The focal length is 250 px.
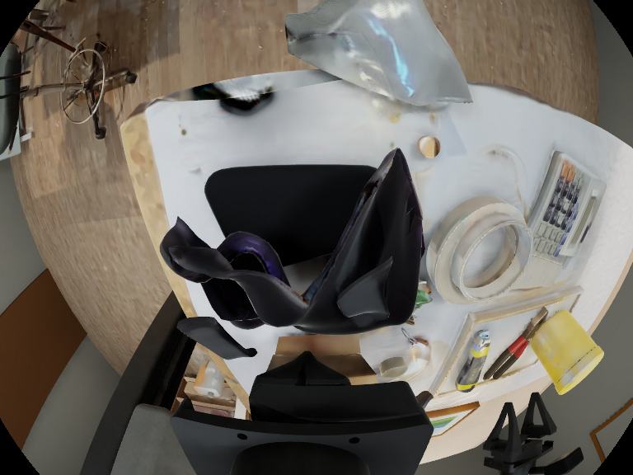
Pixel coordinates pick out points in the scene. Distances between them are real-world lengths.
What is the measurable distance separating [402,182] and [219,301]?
0.428ft

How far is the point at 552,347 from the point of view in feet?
0.764

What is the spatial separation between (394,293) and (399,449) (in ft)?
0.297

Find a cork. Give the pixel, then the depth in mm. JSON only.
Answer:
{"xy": [429, 143], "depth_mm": 161}

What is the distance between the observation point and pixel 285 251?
0.592ft

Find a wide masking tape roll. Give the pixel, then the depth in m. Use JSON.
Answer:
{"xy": [439, 275], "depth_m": 0.200}

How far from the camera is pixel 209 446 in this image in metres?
0.069

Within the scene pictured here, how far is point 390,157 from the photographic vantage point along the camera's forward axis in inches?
4.06

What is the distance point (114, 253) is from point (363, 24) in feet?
5.844

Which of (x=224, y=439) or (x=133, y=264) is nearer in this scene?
(x=224, y=439)

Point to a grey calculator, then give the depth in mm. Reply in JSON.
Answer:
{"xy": [561, 228], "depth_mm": 183}

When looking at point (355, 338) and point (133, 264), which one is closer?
point (355, 338)

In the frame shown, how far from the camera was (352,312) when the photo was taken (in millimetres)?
120

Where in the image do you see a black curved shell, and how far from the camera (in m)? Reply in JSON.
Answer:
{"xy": [347, 301], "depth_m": 0.114}

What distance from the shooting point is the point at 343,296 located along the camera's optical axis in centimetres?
11.2

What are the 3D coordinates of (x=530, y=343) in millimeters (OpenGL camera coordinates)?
(371, -184, -296)

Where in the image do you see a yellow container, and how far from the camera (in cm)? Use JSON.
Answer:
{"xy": [570, 341], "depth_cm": 20.8}

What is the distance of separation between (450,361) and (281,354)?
0.797 ft

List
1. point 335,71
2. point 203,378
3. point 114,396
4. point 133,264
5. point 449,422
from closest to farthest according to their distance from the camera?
point 335,71 → point 114,396 → point 449,422 → point 133,264 → point 203,378

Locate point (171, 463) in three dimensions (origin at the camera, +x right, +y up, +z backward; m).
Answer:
(-0.242, -0.377, -0.245)

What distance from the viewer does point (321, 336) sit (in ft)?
0.829

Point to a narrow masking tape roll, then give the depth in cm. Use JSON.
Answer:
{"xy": [494, 287], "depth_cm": 20.0}

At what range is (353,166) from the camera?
16.3 cm
